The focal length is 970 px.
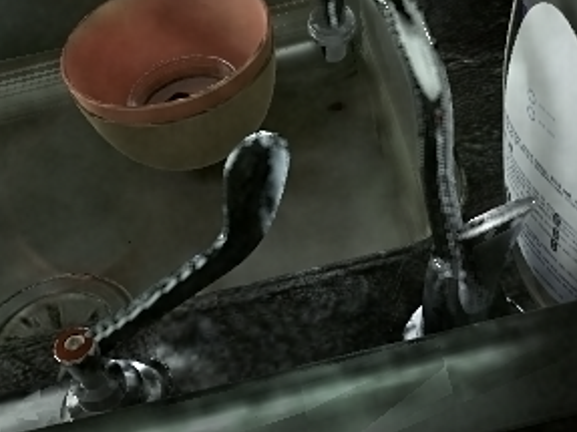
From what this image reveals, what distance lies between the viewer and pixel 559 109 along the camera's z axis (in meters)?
0.292

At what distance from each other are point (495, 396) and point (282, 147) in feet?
0.423

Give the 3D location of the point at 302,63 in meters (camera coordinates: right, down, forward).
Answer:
(0.012, -0.121, 0.773)

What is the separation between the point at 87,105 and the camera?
0.656 metres

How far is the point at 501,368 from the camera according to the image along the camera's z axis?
26.3 cm

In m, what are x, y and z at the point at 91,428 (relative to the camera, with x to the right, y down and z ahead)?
(-0.056, 0.061, 0.276)

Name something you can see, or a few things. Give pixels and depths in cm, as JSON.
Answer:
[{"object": "bowl", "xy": [85, 67], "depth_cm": 71.3}, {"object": "tap handle", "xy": [85, 350], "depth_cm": 34.5}, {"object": "small faucet", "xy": [451, 272], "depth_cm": 35.0}]

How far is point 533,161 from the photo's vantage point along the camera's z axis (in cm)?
32.4

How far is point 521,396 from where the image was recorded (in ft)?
0.839

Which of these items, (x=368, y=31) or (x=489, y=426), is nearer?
(x=489, y=426)

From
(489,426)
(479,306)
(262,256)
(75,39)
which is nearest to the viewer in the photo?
(489,426)

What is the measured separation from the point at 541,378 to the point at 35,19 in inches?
23.97

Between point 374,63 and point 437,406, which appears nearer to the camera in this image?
point 437,406

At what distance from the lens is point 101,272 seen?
0.673 meters

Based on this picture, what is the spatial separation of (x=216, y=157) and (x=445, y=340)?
43.2cm

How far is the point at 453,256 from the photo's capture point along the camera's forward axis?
1.147 feet

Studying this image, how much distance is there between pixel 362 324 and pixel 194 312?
0.077 metres

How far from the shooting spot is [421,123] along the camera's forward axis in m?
0.310
